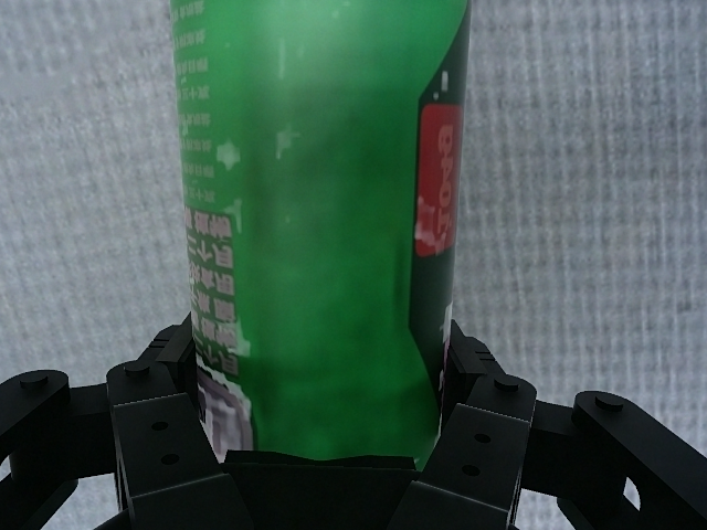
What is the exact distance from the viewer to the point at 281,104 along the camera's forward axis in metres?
0.094

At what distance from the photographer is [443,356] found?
127 mm

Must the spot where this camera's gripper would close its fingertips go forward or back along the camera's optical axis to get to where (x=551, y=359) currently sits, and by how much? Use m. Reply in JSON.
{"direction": "forward", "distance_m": 0.134}

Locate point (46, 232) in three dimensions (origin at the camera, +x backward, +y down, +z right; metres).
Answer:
(-0.256, -0.016, -0.153)

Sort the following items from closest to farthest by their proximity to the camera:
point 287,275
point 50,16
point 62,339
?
point 287,275 < point 50,16 < point 62,339

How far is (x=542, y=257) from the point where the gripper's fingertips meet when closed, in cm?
16.2

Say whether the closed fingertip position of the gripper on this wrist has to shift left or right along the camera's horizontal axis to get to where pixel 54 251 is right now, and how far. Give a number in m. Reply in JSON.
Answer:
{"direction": "left", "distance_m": 0.141}

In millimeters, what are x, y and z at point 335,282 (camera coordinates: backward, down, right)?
(-103, 3, -4)

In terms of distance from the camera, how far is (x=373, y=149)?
0.098 m

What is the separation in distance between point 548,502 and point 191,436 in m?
0.291

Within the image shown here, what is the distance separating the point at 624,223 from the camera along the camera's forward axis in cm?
27.2

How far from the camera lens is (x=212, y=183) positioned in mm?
104

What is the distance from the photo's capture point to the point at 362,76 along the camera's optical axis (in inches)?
3.71

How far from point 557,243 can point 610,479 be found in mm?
183

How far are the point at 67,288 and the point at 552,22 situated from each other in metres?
0.267

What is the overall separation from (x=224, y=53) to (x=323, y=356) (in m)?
0.061

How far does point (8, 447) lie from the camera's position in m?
0.085

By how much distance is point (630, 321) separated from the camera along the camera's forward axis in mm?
285

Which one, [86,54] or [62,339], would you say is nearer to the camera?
[86,54]

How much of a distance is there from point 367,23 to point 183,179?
5.1 cm

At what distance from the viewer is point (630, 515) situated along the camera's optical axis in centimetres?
10.5

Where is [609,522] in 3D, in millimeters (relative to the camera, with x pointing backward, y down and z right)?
(-103, 49, 48)

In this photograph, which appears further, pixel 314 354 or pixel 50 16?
pixel 50 16

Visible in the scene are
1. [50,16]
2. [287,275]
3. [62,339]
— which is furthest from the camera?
[62,339]

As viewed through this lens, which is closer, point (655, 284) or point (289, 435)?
point (289, 435)

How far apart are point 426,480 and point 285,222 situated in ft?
0.169

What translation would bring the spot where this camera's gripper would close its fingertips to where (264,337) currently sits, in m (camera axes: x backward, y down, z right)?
(0.046, -0.009, -0.009)
